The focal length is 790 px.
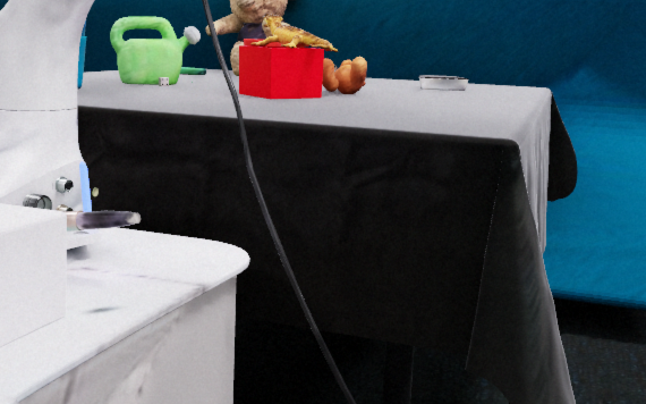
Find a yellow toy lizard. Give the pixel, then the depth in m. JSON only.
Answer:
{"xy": [290, 33], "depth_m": 1.276}

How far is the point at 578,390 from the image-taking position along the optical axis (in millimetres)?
1561

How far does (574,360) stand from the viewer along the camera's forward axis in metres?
1.71

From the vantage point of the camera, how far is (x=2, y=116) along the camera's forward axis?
80.2 centimetres

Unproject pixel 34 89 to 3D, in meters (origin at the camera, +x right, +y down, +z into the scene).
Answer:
(-0.298, -0.116, 0.805)

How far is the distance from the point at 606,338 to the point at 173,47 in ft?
3.84

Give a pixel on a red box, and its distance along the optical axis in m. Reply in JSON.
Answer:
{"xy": [291, 80], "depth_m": 1.248}

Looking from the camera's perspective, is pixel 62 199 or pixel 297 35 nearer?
pixel 62 199

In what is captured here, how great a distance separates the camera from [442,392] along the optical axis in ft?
5.01

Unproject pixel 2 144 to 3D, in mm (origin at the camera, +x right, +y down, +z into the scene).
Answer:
(-327, -58, 796)

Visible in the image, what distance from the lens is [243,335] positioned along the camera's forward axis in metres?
1.76

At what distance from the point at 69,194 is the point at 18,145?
7.6cm

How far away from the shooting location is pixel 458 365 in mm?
1650

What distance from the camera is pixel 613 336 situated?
1854 millimetres

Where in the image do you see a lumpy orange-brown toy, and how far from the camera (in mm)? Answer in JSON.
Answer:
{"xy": [347, 76], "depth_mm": 1374}

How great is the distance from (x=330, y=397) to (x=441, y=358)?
315mm

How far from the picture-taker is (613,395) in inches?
60.97

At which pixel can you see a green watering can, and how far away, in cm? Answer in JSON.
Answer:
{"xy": [155, 61], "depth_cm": 142.2}

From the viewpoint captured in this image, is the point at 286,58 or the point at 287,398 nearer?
the point at 286,58

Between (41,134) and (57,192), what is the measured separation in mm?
63

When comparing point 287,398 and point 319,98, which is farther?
point 287,398
